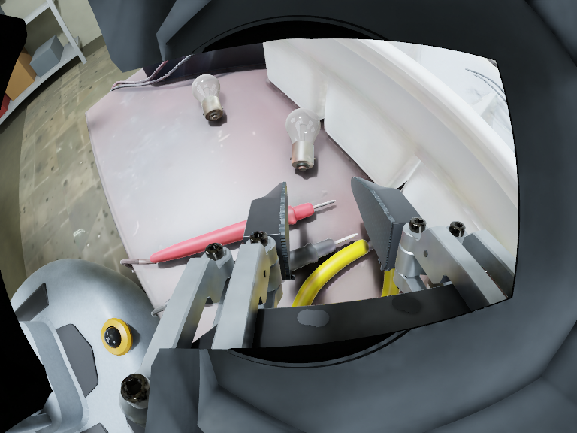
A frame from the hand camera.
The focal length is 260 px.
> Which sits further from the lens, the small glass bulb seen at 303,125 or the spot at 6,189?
The spot at 6,189.
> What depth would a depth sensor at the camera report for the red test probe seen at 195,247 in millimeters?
148 mm.
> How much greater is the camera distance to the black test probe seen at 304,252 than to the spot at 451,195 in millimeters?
33 mm.
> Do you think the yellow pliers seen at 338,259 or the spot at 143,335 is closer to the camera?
The yellow pliers seen at 338,259.
